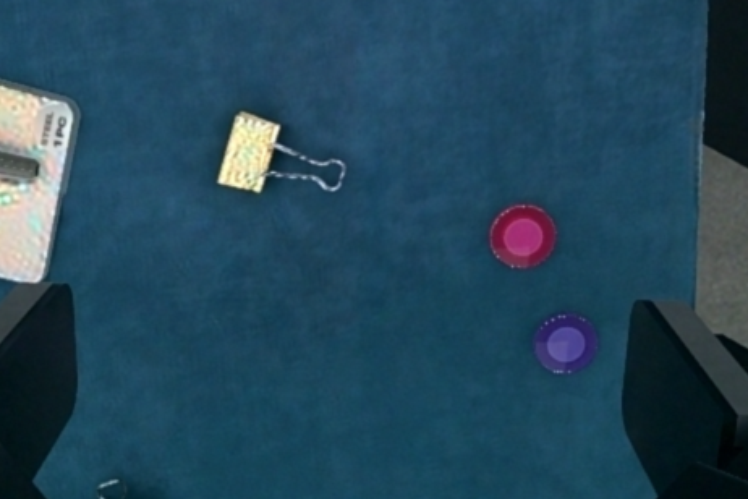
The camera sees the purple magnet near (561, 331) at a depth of 18 inches.
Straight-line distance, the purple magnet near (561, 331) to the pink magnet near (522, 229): 2 inches.
